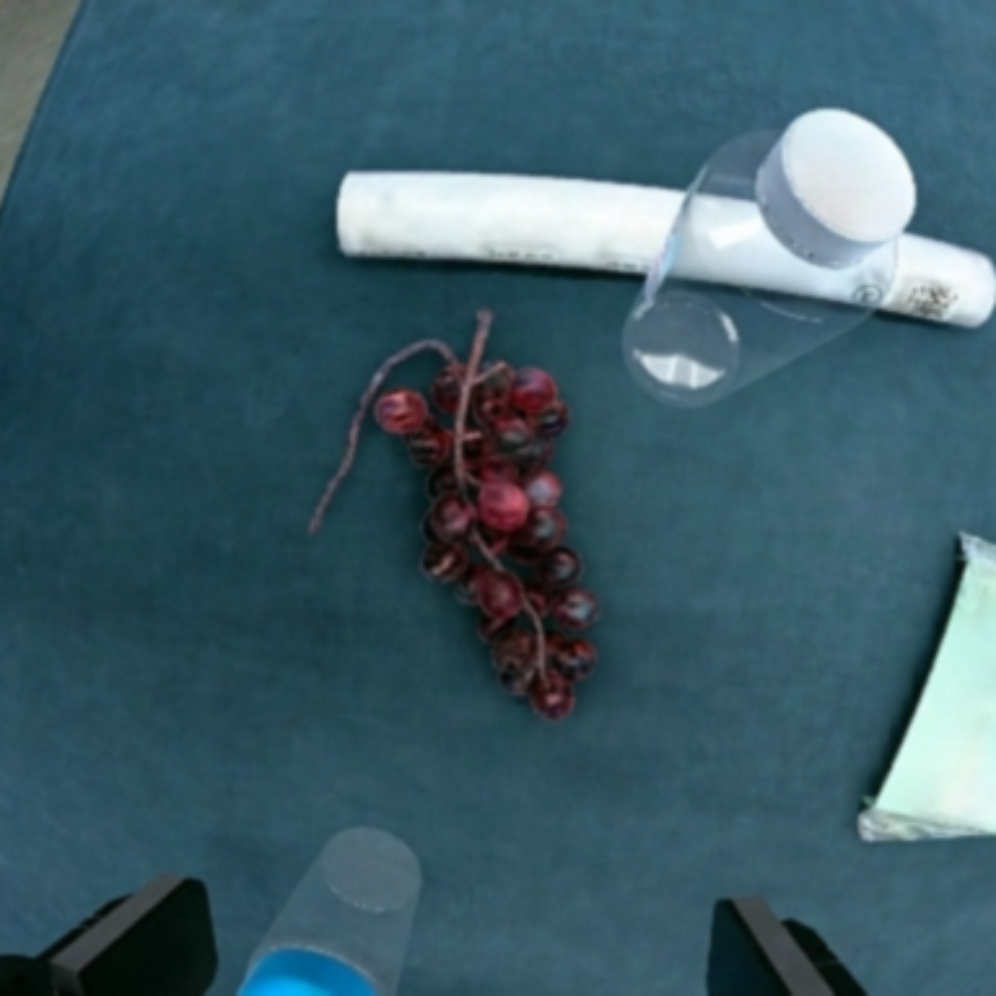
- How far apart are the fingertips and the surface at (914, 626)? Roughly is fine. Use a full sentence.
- The distance from the fingertips to the surface at (914, 626) is 28 centimetres.
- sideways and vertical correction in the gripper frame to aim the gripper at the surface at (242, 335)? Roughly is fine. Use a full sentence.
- To line the gripper up with the surface at (242, 335) in its own frame, it should move 12 centimetres left and 17 centimetres up.
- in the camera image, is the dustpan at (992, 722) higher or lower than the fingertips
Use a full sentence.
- In the camera image, the dustpan at (992, 722) appears higher than the fingertips.
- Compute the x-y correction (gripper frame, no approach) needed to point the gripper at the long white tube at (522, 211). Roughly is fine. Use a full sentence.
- To line the gripper up with the long white tube at (522, 211) in its own frame, it should move 1 centimetre to the right and 21 centimetres up.
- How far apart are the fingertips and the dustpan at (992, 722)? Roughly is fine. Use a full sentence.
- The distance from the fingertips to the dustpan at (992, 722) is 30 centimetres.
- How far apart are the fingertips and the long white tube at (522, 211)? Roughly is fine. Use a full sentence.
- The distance from the fingertips to the long white tube at (522, 211) is 25 centimetres.
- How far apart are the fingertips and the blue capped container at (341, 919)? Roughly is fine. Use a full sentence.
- The distance from the fingertips to the blue capped container at (341, 919) is 14 centimetres.
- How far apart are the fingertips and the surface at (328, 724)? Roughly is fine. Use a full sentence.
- The distance from the fingertips to the surface at (328, 724) is 21 centimetres.
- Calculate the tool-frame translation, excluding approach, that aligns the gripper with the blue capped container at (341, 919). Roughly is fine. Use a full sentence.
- The alignment correction needed for the blue capped container at (341, 919) in the tool frame is 5 centimetres left and 7 centimetres down.
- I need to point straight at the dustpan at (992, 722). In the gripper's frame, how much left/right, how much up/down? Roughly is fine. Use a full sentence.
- In the gripper frame, pointing the fingers straight at the dustpan at (992, 722) calls for a shift of 24 centimetres right and 2 centimetres down.
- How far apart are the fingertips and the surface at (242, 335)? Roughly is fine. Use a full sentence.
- The distance from the fingertips to the surface at (242, 335) is 28 centimetres.
